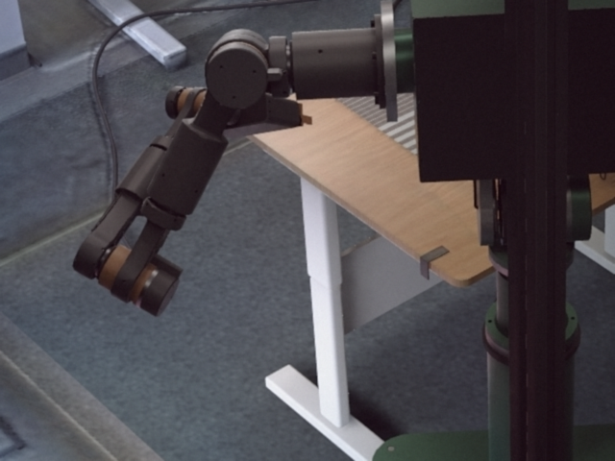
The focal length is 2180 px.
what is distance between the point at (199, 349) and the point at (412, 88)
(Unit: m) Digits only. 1.42
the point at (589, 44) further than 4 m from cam no
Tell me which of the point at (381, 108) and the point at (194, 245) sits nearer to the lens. point at (381, 108)
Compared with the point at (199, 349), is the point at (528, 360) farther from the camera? no
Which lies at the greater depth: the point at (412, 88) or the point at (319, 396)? point at (319, 396)
